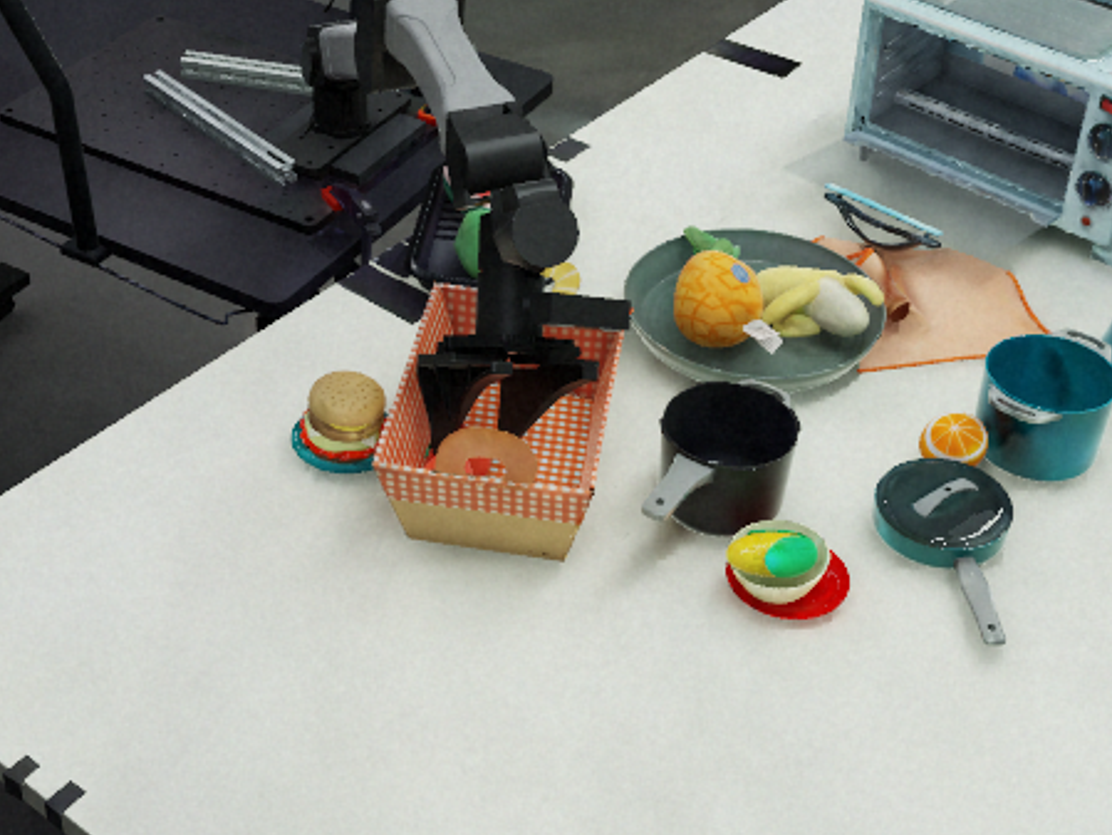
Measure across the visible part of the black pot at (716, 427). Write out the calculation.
Real size: about 14.0 cm
Edge pixels: (704, 535), (740, 382)
Size in the image = sqrt((740 - 704)^2 + (535 - 382)^2) = 157 px
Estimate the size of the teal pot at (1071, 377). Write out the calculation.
Real size: about 11.1 cm
Edge pixels: (978, 389), (1110, 416)
Size in the image = sqrt((1110 - 978)^2 + (416 - 389)^2) = 135 px
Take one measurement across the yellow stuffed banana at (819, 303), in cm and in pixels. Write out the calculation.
Real size: about 6.1 cm
Edge pixels: (819, 270), (819, 333)
Size in the image = 333 - 270 = 63 px
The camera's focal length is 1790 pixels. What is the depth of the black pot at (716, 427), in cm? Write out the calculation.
Distance from the camera = focal length * real size / size in the image = 1790 * 14.0 / 157 = 159.6 cm
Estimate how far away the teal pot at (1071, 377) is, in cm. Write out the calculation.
Distance from the camera = focal length * real size / size in the image = 1790 * 11.1 / 135 = 147.2 cm
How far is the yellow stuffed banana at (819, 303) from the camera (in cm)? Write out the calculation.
Distance from the camera = focal length * real size / size in the image = 1790 * 6.1 / 63 = 173.3 cm
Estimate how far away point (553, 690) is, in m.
1.378
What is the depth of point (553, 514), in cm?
144.1
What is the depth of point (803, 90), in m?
2.141
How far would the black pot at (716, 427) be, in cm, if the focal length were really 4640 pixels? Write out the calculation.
Distance from the camera = focal length * real size / size in the image = 4640 * 14.0 / 157 = 413.8 cm
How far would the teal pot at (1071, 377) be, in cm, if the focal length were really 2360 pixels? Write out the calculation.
Distance from the camera = focal length * real size / size in the image = 2360 * 11.1 / 135 = 194.0 cm
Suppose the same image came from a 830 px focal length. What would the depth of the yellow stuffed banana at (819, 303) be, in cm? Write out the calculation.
Distance from the camera = focal length * real size / size in the image = 830 * 6.1 / 63 = 80.4 cm
